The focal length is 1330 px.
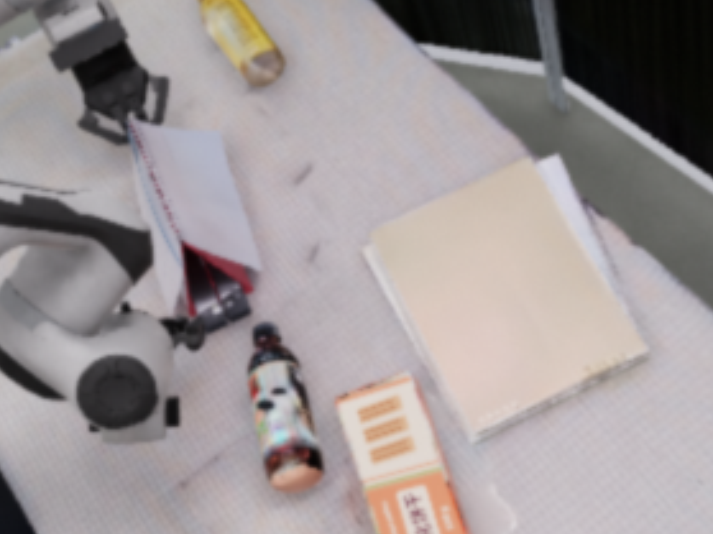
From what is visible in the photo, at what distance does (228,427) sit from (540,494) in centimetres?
35.8

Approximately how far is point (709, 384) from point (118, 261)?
2.006 ft

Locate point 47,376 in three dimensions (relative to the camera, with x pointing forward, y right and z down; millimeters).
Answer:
(1159, -270, 96)

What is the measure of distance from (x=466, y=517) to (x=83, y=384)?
1.410 feet

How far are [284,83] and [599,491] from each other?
694 millimetres

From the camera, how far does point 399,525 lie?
1315 mm

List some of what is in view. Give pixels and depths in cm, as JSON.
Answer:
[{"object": "yellow bottle", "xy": [236, 24], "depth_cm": 170.7}, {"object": "desk calendar", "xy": [213, 218], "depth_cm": 152.6}, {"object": "beige notebook", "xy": [504, 259], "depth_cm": 147.0}, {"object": "orange biscuit box", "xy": [405, 430], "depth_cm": 137.0}, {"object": "dark brown bottle", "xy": [282, 381], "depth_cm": 141.0}]

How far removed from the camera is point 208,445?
1.458 meters

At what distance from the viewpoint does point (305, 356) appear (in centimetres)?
148.8

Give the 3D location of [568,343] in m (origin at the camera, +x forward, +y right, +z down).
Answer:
(1.395, 0.224, 0.081)

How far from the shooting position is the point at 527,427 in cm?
137.4

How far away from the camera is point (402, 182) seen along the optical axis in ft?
5.192

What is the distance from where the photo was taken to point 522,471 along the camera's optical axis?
134.9 centimetres

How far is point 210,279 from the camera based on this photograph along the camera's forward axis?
5.170 feet

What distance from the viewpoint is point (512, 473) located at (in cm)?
135.1
